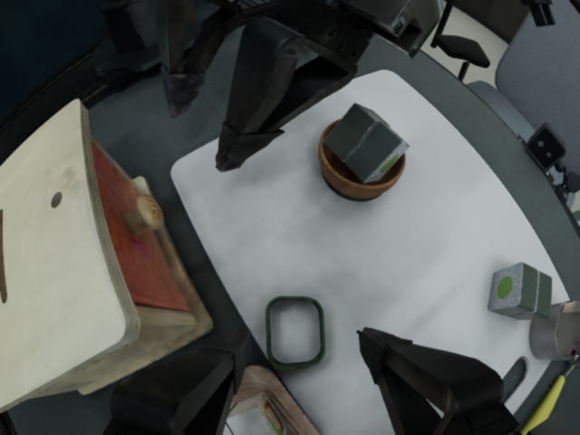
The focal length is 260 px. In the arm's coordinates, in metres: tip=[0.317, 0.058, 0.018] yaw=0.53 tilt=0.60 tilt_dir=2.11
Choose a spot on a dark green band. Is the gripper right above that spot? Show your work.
Dark green band: pixel (292, 366)
Going straight down, the gripper lands at: (300, 331)
Gap right in the image ≈ -0.007 m
Gap up in the image ≈ -0.022 m
Image right, in the arm's axes = (cos(yaw), sin(yaw)) = (cos(0.53), sin(0.53)) = (0.863, 0.506)
Image up, in the arm's axes = (-sin(yaw), cos(yaw)) = (-0.506, 0.863)
Move = gap right · image right + gap up · image up = -0.007 · (0.863, 0.506) + (-0.022) · (-0.506, 0.863) = (0.005, -0.023) m
New position = tip + move = (0.317, 0.058) + (0.005, -0.023) = (0.322, 0.035) m
Distance to move = √(0.005² + (-0.023)²) = 0.024 m
Lined up (within 0.02 m)? 0.024 ≥ 0.02, so no
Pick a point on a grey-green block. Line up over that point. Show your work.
Grey-green block: pixel (516, 279)
Going straight down, the gripper lands at: (300, 331)
Gap right in the image ≈ 0.162 m
Gap up in the image ≈ 0.020 m
Image right, in the arm's axes = (cos(yaw), sin(yaw)) = (cos(0.53), sin(0.53)) = (0.863, 0.506)
Image up, in the arm's axes = (-sin(yaw), cos(yaw)) = (-0.506, 0.863)
Move = gap right · image right + gap up · image up = 0.162 · (0.863, 0.506) + 0.020 · (-0.506, 0.863) = (0.130, 0.099) m
New position = tip + move = (0.317, 0.058) + (0.130, 0.099) = (0.447, 0.157) m
Distance to move = √(0.130² + 0.099²) = 0.163 m
Lined up to begin with (within 0.02 m)? 0.163 ≥ 0.02, so no
